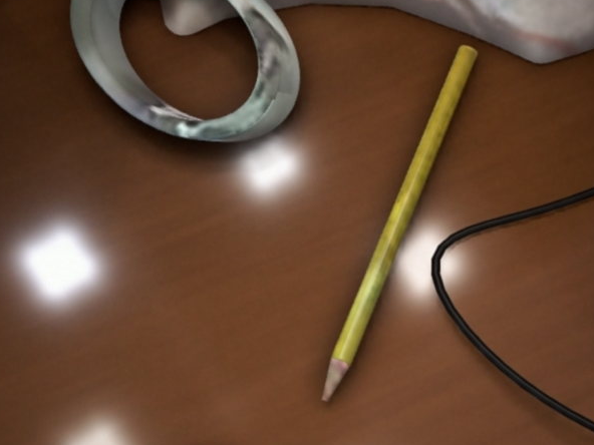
| line length the yellow stick located at x=442, y=105 to pixel x=204, y=6 (meters) | 0.103 |
| line length pixel x=509, y=156 to pixel x=498, y=323 (meters) | 0.066 |
| line length pixel x=285, y=25 to pixel x=119, y=398 (meters) | 0.162 |
| line length pixel x=259, y=328 to pixel x=30, y=279 (meters) | 0.088 |
| the yellow stick located at x=442, y=105 depth value (meters) | 0.425 |
| camera depth of pixel x=119, y=398 (meters) | 0.397 |
| pixel x=498, y=323 camera depth (meters) | 0.402 |
